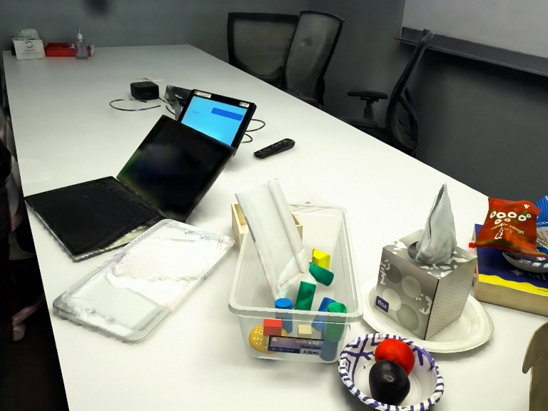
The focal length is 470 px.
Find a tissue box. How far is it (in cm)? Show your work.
Position in the image: (400, 272)
Edges: (380, 264), (465, 305)
Size in pixels = sqrt((465 - 380)^2 + (305 - 264)^2) = 94 px
True size ≈ 16.6 cm
Depth = focal length * true size / size in pixels = 470 * 16.6 / 94 = 83.0 cm
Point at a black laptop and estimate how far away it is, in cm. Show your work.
Position in the image: (93, 222)
Edges: (57, 238), (220, 141)
Size in pixels = sqrt((220 - 57)^2 + (238 - 141)^2) = 190 px
True size ≈ 43.2 cm
Depth = focal length * true size / size in pixels = 470 * 43.2 / 190 = 106.9 cm
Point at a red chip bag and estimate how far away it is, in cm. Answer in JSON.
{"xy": [506, 227], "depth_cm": 90.0}
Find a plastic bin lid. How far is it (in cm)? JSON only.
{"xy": [110, 304], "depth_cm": 83.7}
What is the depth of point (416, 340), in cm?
76.9
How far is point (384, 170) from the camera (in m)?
1.473
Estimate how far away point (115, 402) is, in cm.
66.3
